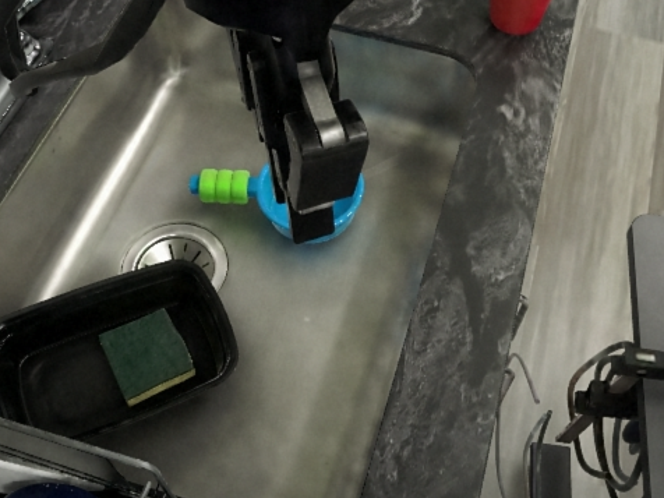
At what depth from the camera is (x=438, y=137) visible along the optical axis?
94.1 cm

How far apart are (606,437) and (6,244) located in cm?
117.0

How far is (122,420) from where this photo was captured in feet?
2.38

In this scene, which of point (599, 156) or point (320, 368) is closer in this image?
point (320, 368)

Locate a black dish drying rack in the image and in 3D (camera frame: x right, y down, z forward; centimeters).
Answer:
(13,437), at (-19.0, 11.2, 48.3)

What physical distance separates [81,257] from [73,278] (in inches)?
1.02

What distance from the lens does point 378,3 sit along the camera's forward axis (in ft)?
2.85

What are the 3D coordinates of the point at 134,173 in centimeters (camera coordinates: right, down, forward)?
(-23.1, -8.9, 92.8)

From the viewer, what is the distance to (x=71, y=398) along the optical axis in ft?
2.56

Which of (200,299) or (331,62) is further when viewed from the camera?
(200,299)

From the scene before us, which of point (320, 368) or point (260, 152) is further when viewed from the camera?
point (260, 152)

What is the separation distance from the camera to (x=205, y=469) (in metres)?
0.75

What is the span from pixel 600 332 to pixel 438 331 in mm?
1063

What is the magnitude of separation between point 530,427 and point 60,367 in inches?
39.09

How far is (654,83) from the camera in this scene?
77.55 inches

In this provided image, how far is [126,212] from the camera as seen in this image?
90.1 cm

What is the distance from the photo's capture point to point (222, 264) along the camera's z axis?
0.87m

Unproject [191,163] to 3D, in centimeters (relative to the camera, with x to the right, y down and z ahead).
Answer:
(-16.7, -10.2, 93.9)
